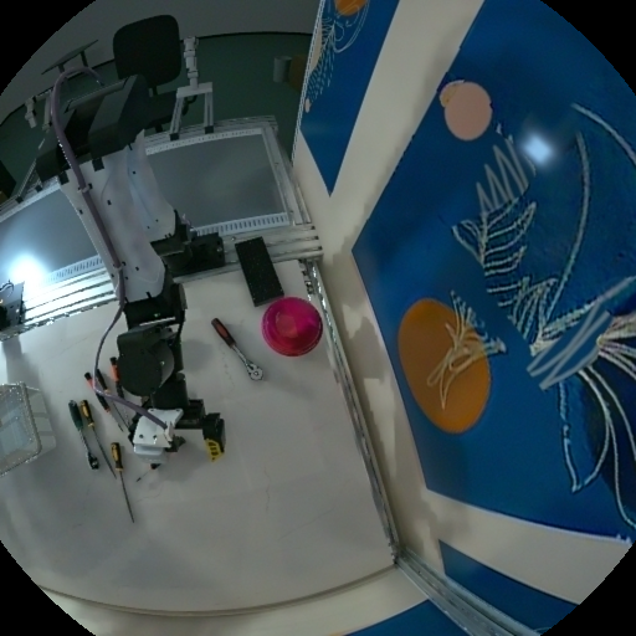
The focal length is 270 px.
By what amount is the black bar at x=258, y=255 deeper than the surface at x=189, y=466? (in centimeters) 13.9 cm.
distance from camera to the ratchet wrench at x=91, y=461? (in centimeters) 33.6 cm.
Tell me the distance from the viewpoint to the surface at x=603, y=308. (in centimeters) 9.6 cm.
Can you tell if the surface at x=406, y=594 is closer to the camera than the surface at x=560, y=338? Nope.
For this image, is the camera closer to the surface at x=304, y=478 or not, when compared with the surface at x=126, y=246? Nope.
